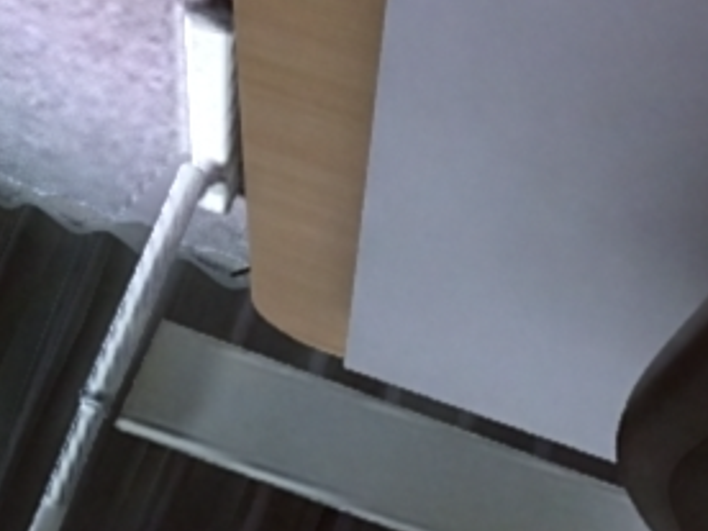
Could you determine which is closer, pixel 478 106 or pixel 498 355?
pixel 478 106

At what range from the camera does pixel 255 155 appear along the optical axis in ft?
1.236

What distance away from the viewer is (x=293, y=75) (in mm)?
331

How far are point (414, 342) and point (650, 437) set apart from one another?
16.8cm

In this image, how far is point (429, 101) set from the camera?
282mm

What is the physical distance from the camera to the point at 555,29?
0.246 m

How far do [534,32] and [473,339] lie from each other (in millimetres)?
155

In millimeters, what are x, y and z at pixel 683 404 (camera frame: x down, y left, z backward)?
(22, -52, -224)

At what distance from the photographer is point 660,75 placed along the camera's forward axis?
24.8cm

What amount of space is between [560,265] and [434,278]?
4.2 cm

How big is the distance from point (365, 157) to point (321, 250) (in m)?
0.069

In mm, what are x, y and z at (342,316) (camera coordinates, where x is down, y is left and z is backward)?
(17, 4, -466)

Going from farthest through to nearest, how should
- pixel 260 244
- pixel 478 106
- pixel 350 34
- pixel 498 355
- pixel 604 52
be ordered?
pixel 260 244 > pixel 498 355 > pixel 350 34 > pixel 478 106 > pixel 604 52

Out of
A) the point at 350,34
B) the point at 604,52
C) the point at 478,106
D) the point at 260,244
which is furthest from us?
the point at 260,244

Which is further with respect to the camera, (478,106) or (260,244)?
(260,244)

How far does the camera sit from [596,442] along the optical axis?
433mm

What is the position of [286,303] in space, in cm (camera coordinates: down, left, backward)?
(1.3, 2.3, -47.4)

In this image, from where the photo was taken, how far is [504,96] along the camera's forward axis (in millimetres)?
271

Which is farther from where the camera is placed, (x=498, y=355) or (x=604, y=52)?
(x=498, y=355)

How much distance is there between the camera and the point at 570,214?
30.5 centimetres

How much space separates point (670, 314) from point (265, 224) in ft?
0.439

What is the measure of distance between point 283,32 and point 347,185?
0.226 feet

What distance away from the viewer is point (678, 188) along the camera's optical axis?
11.02 inches
